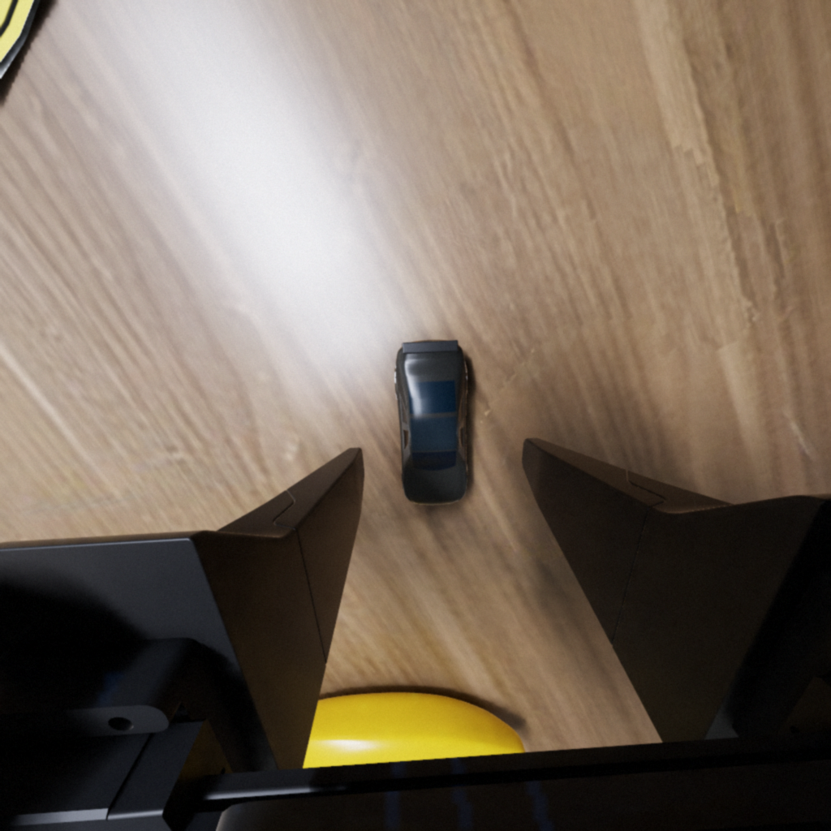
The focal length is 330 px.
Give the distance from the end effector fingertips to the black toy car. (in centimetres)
approx. 2.0 cm

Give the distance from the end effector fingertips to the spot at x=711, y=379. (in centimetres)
approx. 12.6 cm

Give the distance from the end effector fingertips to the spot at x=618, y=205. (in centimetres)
approx. 11.8 cm

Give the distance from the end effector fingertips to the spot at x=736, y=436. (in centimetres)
approx. 14.1 cm

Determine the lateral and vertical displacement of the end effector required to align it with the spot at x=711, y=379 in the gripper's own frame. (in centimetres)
right by 12.0 cm / up by 1.7 cm

